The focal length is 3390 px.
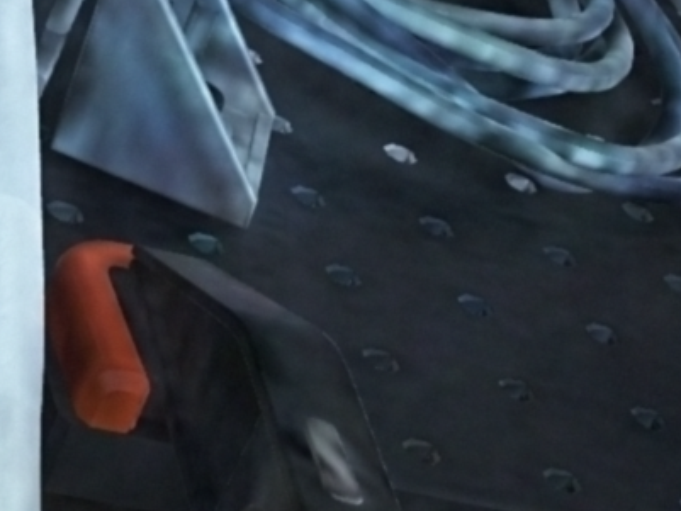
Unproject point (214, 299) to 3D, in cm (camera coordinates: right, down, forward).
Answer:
(-1.8, 0.6, 48.4)

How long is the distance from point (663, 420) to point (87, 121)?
0.11 metres

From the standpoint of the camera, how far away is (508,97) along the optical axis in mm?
640

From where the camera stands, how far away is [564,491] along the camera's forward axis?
1.764 feet

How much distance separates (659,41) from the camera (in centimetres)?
69.0

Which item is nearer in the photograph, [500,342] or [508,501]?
[508,501]

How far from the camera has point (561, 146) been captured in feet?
2.02

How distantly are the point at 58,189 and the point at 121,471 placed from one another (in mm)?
71

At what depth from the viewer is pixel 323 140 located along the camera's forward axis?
61.5 centimetres

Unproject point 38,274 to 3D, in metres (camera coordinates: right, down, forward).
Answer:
(-0.043, 0.003, 0.477)

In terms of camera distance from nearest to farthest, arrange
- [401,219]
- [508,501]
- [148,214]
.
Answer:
[508,501], [148,214], [401,219]

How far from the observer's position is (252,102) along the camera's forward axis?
1.945ft

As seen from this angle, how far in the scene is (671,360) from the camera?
0.59 meters

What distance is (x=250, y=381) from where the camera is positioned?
1.553 ft

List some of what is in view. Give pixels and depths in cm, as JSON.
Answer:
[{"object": "metal bracket", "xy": [189, 68], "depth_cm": 55.1}, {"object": "grey cable coil", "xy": [422, 43], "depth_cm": 64.1}]

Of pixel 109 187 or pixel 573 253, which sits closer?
pixel 109 187

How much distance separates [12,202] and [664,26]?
0.806ft

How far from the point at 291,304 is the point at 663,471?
0.07 meters
